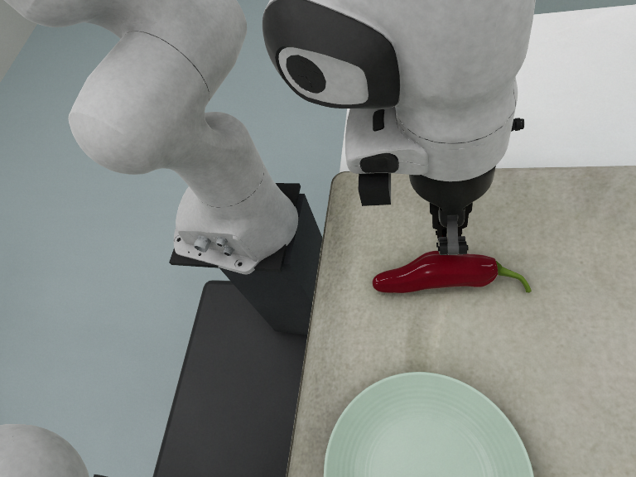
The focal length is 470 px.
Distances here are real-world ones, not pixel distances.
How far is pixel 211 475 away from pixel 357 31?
97.9 centimetres

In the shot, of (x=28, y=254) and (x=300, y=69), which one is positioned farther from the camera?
(x=28, y=254)

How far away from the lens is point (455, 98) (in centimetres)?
29.4

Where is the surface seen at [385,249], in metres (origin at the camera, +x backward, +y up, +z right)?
(-0.606, -0.014, 0.088)

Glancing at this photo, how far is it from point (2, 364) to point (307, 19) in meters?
1.78

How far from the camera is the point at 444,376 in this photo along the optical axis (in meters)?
0.48

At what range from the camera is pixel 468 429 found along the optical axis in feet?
1.56

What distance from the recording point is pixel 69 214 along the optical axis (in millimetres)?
1890

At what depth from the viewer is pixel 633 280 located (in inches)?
20.54

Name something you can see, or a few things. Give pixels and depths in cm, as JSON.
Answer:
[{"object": "red pepper", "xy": [484, 267], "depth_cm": 52.7}]

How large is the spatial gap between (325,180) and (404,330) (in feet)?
3.93

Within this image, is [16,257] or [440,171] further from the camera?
[16,257]

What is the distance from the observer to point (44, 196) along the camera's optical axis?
1.97 m

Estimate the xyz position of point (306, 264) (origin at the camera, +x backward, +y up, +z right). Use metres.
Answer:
(-0.861, -0.048, -0.021)

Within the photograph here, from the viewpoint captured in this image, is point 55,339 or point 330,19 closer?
point 330,19

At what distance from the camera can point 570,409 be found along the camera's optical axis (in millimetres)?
472

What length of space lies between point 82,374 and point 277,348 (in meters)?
0.81

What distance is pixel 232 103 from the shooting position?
6.612 ft
